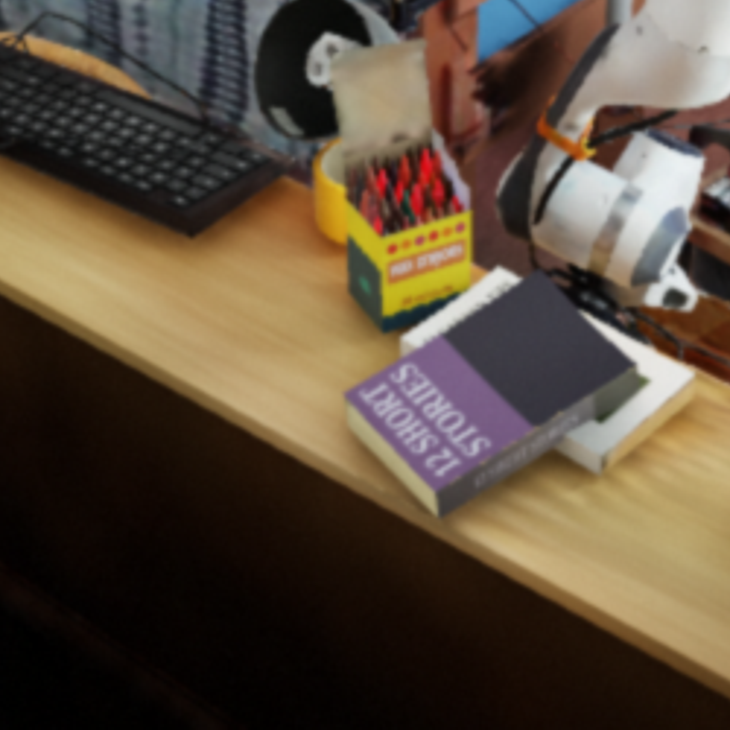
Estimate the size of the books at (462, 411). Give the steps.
Actual size ≈ 17.1 cm
Edge pixels: (385, 461), (595, 326)
Apparent size = √((595 - 385)² + (461 - 326)²) = 250 px
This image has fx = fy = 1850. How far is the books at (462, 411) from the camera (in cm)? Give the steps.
Distance from the camera = focal length · actual size / apparent size = 1850 · 17.1 / 250 = 126.5 cm
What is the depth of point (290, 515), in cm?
136.4
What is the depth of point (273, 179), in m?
1.481
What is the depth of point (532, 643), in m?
1.246
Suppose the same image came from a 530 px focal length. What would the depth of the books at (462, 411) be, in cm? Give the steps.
Distance from the camera = focal length · actual size / apparent size = 530 · 17.1 / 250 = 36.3 cm
